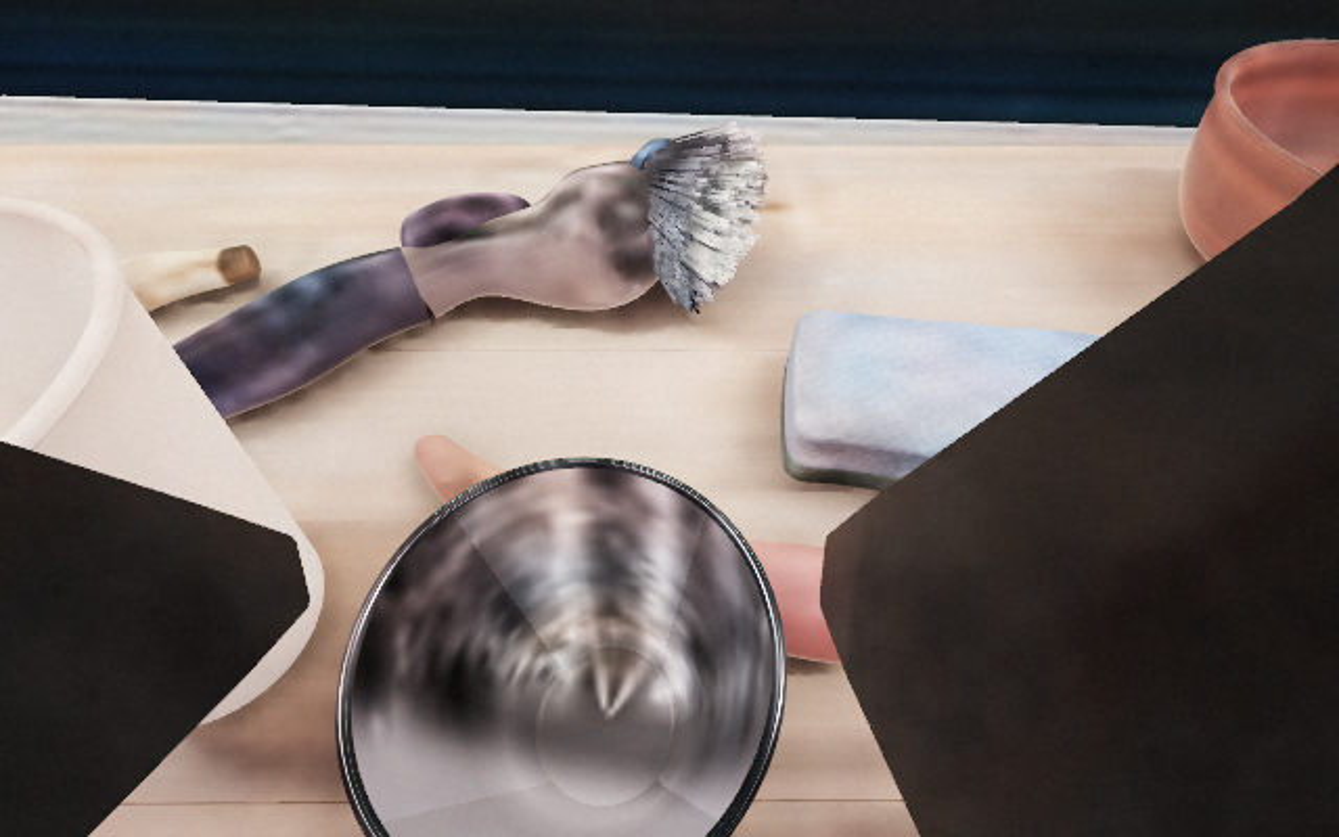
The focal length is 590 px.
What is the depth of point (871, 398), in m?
0.19
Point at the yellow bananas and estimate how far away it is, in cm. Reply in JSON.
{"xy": [168, 268], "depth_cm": 23.7}
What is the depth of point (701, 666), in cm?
13.4
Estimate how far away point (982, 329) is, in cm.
20.3
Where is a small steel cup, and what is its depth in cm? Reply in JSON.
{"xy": [465, 693], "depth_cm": 12.3}
